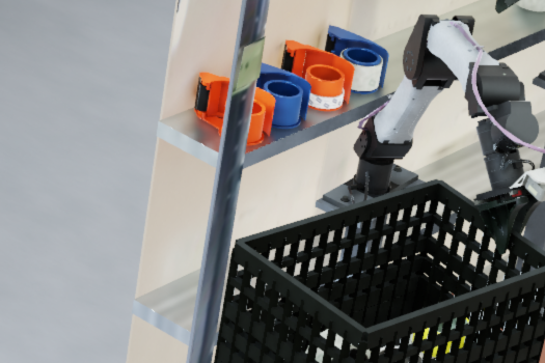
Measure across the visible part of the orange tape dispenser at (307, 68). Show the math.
Real size ≈ 14.4 cm
Edge pixels: (282, 61), (352, 81)
Size in the image = √((352 - 282)² + (81 - 61)²) = 73 px
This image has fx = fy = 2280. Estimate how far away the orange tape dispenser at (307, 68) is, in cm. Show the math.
Distance from the camera = focal length × real size / size in the image = 2280 × 14.4 / 73 = 449.8 cm
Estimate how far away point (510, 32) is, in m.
4.87
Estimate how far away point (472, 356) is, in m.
3.53
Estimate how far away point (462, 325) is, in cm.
346.4
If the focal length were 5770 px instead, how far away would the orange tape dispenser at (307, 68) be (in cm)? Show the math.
Distance from the camera = focal length × real size / size in the image = 5770 × 14.4 / 73 = 1138.2 cm
